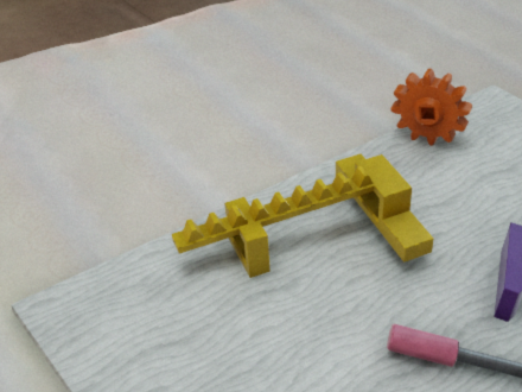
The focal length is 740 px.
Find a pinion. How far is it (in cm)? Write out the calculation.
Location: (428, 102)
Endpoints: (396, 97), (464, 116)
Size in the image = sqrt((464 - 396)**2 + (116 - 97)**2) = 71 px
True size ~ 4.7 cm
Distance from the camera = focal length * true size / size in the image = 740 * 4.7 / 71 = 49.0 cm
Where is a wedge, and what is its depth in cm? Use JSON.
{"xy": [516, 258], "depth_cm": 39.4}
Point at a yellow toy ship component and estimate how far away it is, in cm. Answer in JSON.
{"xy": [403, 234], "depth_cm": 40.7}
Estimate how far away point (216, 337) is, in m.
0.369
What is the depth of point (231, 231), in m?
0.392
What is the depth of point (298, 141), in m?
0.518
